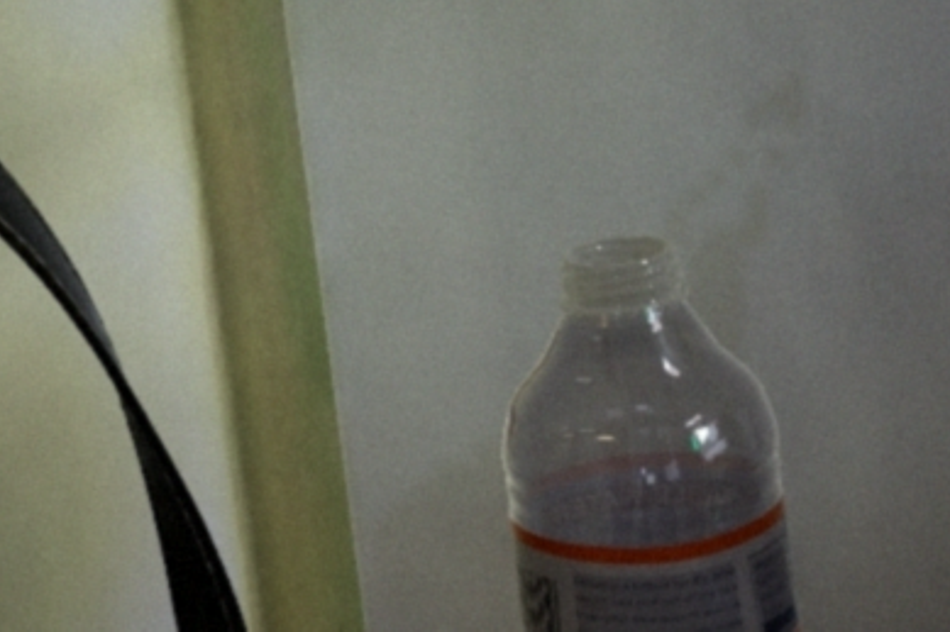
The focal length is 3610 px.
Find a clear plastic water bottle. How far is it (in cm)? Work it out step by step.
Pixel: (658, 403)
Edge pixels: (503, 457), (776, 426)
Span in pixels = sqrt((776 - 503)^2 + (457 - 426)^2) = 275 px
Actual span ≈ 6.2 cm
Distance = focal length * actual span / span in pixels = 3610 * 6.2 / 275 = 81.4 cm
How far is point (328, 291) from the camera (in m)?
1.41
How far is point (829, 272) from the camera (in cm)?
131.2
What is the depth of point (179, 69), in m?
1.43
